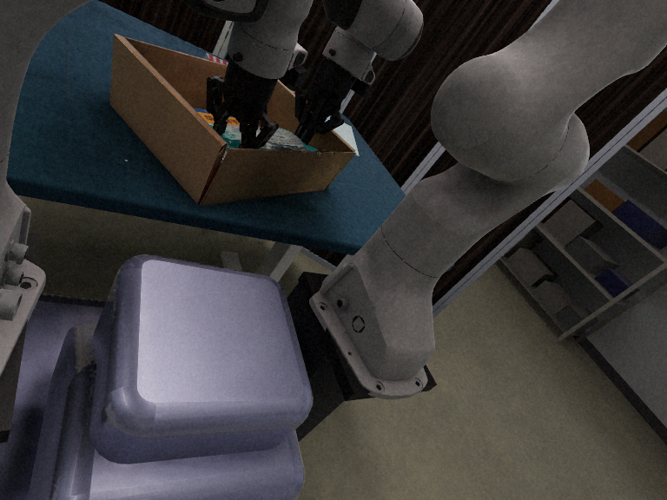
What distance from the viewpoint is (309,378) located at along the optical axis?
58.0cm

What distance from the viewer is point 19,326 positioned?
1.058ft

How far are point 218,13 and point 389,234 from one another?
0.339 m

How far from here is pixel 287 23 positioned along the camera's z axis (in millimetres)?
501

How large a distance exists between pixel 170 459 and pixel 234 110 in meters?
0.497

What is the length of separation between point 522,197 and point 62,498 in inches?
21.54

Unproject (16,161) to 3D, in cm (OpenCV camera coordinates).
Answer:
(-38.4, -10.8, 47.0)

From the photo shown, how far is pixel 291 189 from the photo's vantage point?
0.783m

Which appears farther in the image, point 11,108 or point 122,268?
point 122,268

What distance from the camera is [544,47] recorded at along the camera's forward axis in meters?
0.368

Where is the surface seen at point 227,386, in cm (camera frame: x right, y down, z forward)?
(-10.3, 13.3, 37.8)

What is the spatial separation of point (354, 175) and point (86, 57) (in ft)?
2.139

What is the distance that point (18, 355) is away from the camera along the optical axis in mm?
311

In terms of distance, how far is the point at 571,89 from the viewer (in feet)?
1.198

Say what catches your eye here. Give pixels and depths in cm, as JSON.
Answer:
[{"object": "cardboard box", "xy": [166, 116], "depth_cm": 59.5}]

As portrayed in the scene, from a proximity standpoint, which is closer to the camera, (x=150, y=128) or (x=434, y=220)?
(x=434, y=220)

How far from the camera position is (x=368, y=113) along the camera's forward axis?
1513 mm

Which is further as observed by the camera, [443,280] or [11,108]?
[443,280]
